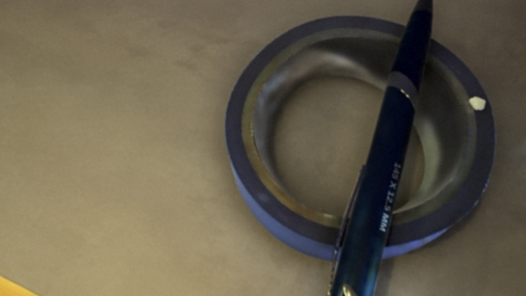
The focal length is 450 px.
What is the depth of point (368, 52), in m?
0.183
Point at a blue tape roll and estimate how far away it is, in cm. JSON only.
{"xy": [375, 47], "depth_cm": 18.0}
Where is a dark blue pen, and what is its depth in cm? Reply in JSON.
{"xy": [374, 186], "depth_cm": 14.2}
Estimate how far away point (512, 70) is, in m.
0.191
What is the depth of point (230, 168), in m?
0.189
